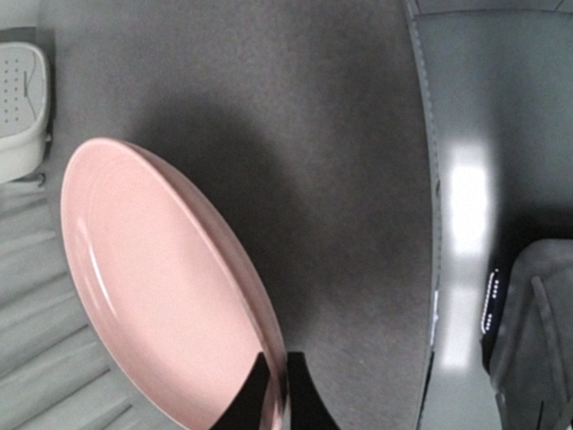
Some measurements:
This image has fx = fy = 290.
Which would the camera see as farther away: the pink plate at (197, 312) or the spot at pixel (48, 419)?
the spot at pixel (48, 419)

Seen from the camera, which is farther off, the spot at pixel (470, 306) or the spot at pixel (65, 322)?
the spot at pixel (470, 306)

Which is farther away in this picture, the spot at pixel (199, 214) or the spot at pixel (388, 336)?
the spot at pixel (388, 336)

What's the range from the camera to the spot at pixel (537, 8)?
40.9 centimeters

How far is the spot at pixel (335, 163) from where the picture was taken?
12.4 centimeters

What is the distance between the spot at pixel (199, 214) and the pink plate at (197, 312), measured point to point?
7.8 centimeters

